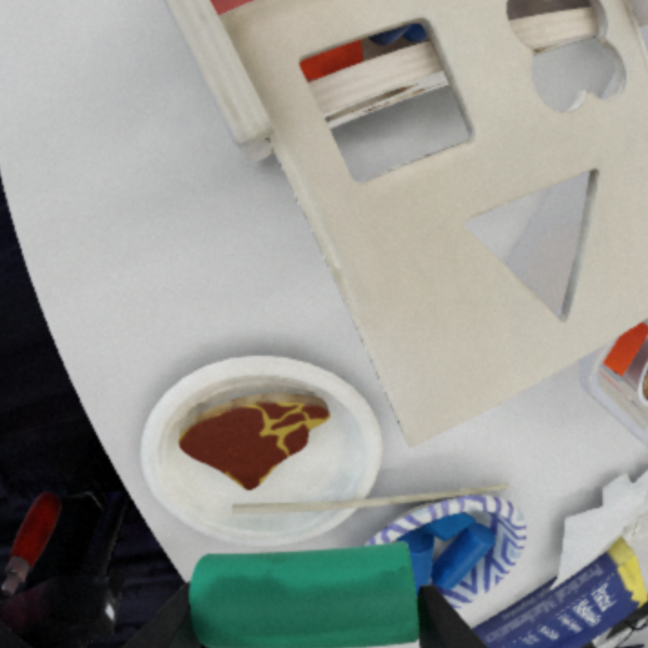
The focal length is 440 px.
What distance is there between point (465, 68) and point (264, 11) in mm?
51

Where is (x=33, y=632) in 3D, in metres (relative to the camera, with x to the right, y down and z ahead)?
(-0.172, 0.178, 0.172)

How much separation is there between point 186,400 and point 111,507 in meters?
0.134

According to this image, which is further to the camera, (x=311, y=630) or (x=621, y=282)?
(x=621, y=282)

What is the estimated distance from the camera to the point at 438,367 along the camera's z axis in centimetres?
12.1

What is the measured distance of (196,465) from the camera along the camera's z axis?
272 millimetres

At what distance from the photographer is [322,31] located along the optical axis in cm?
8.8

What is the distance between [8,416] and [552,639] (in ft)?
4.460

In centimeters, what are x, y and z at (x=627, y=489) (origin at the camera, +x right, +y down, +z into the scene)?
(28.8, 15.3, 32.7)

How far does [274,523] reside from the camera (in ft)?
0.947

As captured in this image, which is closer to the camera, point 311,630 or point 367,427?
point 311,630

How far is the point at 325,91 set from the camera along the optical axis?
0.099 m

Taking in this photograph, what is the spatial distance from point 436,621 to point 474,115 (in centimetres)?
12.8

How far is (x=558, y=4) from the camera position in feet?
0.385

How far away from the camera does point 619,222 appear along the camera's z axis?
0.113m

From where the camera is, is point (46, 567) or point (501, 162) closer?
point (501, 162)

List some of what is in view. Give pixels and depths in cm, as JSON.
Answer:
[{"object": "wooden shape sorter box", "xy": [411, 271], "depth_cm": 11.1}, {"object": "green block", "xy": [222, 616], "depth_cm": 9.4}, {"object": "toy steak", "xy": [240, 432], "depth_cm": 25.0}]

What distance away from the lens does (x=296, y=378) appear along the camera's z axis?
0.797 ft
